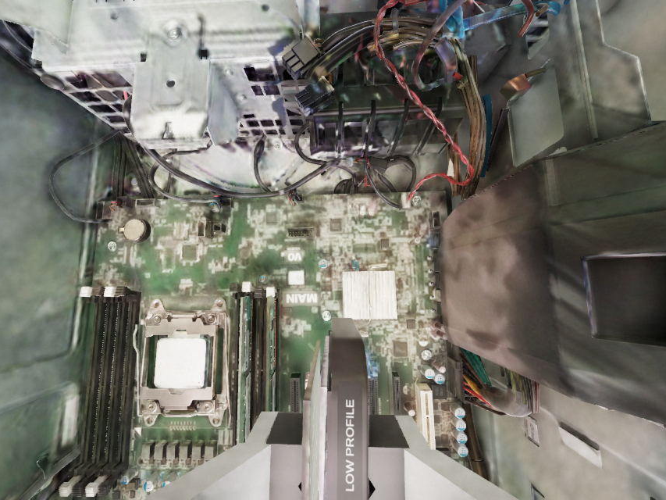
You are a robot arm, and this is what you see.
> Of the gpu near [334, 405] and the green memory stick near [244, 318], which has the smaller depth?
The gpu.
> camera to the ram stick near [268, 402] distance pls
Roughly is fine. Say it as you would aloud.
Seven inches.
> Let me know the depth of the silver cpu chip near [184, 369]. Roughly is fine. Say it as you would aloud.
Eight inches.
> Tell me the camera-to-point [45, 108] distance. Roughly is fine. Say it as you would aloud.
Seven inches.
